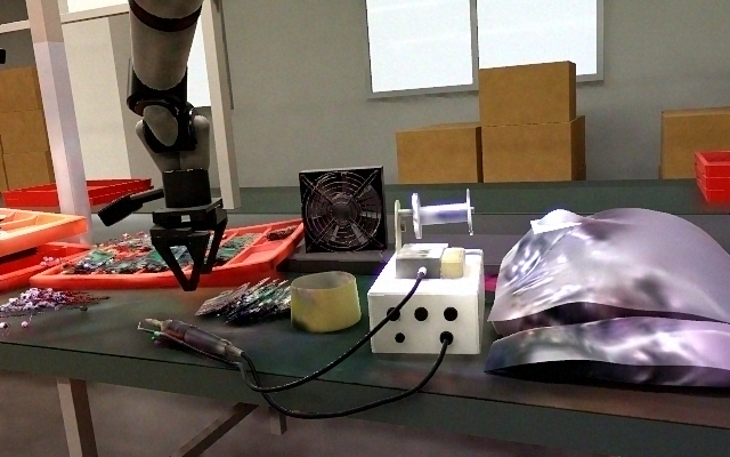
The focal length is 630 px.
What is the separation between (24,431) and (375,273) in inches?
67.53

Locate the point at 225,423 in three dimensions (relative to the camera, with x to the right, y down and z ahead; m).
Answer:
(-0.367, 0.511, 1.658)

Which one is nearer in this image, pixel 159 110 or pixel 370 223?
pixel 159 110

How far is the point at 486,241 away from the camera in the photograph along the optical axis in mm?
985

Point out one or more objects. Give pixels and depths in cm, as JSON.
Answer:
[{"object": "black fan", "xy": [331, 194], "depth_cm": 96.7}, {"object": "yellow container", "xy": [330, 304], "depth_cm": 69.8}, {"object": "orange tray", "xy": [41, 227], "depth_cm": 106.7}, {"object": "white box", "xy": [432, 306], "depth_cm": 60.0}, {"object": "circuit board", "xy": [213, 305], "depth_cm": 80.4}]

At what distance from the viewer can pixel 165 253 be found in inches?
29.66

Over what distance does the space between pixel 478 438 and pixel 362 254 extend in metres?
1.079

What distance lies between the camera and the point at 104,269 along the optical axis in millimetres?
1003

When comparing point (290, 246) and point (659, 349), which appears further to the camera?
point (290, 246)

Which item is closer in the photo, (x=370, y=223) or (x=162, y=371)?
(x=162, y=371)

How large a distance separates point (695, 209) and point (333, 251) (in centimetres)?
73.7

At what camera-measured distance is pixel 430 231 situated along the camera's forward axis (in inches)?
48.46

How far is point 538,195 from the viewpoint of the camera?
5.035 feet

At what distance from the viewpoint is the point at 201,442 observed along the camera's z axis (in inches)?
61.73

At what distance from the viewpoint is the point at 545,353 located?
1.795ft

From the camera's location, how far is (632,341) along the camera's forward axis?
530mm

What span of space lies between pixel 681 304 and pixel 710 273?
0.049 meters

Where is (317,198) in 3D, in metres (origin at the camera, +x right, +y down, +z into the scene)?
(-0.075, -0.048, 1.001)
